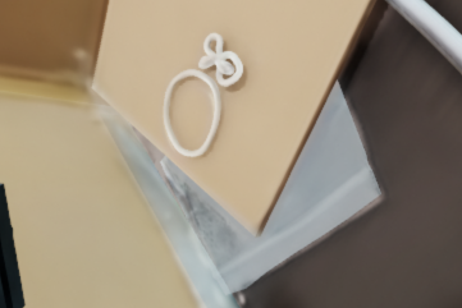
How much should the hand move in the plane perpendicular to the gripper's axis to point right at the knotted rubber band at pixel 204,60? Left: 2.0cm and up: 3.2cm
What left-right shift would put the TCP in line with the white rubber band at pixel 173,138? Left: 3.9cm
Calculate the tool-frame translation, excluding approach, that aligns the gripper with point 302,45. Right: 2.2cm and up: 3.8cm
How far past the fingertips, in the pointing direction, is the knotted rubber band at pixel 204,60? 15.0cm
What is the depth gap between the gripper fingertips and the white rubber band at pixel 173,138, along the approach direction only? 16.2cm
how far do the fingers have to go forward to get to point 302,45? 11.1cm
